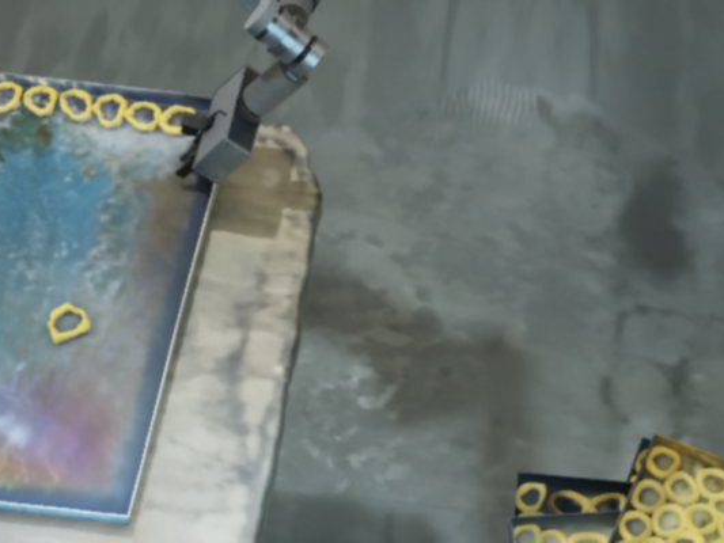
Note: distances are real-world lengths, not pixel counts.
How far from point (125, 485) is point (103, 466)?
1.63 inches

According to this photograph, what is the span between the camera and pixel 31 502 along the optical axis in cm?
266.8

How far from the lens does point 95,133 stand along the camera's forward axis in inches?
120.73

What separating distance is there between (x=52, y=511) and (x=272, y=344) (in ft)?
1.279

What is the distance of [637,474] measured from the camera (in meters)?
2.889

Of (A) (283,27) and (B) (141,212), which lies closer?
(A) (283,27)

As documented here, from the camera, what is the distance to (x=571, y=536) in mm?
2883

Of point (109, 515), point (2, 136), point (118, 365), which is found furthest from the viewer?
point (2, 136)

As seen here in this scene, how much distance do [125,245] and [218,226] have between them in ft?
0.437

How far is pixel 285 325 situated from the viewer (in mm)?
2859

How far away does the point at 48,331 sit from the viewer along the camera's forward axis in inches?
111.76

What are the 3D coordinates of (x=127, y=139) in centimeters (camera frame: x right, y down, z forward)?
(-34.2, -19.3, 306.1)

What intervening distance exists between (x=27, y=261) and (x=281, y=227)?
1.173 feet

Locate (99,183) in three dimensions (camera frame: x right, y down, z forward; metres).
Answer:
(-0.375, -0.125, 3.006)

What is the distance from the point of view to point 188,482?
8.848 feet

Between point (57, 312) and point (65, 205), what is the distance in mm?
199

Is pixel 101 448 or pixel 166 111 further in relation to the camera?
pixel 166 111

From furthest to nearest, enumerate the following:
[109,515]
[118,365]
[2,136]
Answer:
1. [2,136]
2. [118,365]
3. [109,515]

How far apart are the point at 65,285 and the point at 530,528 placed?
2.365 feet

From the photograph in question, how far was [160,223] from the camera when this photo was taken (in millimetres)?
2962

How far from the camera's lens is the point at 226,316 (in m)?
2.866

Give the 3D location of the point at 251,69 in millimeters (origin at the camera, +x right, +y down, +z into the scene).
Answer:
(-153, -281, 2926)

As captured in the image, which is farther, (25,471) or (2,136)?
(2,136)
